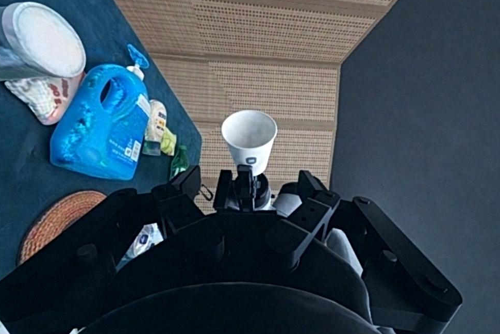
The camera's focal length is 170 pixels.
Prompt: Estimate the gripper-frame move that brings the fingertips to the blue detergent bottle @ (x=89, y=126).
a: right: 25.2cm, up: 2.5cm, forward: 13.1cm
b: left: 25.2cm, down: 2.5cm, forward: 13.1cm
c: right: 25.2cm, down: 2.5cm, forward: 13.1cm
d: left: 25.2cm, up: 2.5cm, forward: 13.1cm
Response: d

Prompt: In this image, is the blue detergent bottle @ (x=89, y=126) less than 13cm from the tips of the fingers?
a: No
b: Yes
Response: a

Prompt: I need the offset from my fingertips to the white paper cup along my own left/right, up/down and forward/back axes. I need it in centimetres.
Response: left: 1.0cm, up: 0.5cm, forward: 13.2cm

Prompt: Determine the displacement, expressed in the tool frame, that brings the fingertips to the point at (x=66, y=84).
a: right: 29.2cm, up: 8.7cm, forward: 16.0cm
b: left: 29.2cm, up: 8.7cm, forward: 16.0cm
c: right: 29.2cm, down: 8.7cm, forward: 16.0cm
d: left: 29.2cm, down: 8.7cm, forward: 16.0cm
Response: b

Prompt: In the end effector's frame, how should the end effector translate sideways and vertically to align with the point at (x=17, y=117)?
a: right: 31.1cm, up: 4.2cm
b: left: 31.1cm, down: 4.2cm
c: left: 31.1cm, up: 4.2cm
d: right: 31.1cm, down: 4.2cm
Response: c

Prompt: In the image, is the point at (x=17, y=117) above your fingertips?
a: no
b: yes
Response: b

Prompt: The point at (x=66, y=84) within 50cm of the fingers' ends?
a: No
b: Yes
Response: b

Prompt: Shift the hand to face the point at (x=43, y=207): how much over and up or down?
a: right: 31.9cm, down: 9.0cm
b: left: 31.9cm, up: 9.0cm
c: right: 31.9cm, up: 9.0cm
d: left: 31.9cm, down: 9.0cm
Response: d

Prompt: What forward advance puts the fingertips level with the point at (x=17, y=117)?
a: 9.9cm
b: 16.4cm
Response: a

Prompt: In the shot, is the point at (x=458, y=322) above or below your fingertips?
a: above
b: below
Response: b

